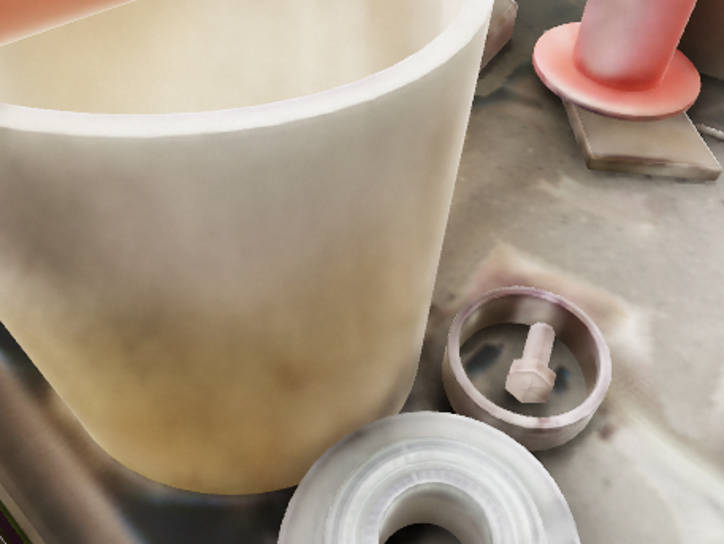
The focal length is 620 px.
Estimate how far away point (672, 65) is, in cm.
21.0
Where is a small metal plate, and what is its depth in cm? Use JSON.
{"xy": [612, 153], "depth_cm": 18.3}
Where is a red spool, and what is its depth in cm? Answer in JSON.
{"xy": [618, 29], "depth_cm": 18.4}
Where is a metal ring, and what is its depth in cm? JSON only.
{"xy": [501, 308], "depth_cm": 14.2}
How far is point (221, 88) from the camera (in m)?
0.13
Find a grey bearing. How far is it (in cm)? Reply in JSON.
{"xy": [449, 470], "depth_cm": 10.2}
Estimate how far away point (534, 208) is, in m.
0.17
